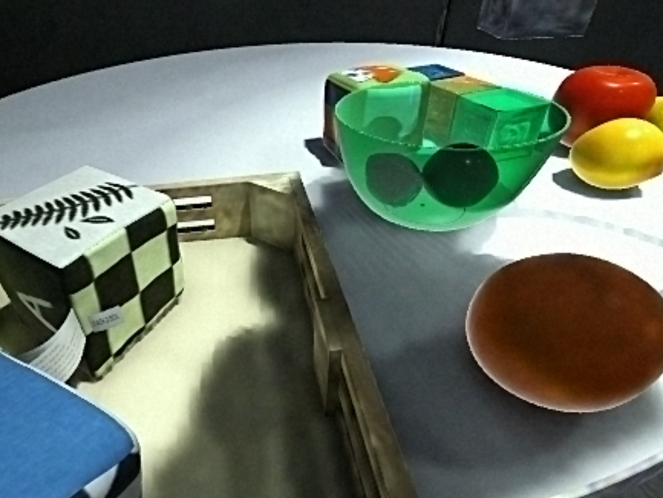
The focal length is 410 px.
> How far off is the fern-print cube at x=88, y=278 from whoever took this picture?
Approx. 16.9 centimeters
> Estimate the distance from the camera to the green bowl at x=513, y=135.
Approx. 36.0 centimeters
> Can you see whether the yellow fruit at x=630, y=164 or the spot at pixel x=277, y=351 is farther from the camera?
The yellow fruit at x=630, y=164
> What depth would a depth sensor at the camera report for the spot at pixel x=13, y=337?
Approx. 21.4 centimeters
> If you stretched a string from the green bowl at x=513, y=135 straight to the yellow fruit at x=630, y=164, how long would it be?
Approx. 8.8 centimeters
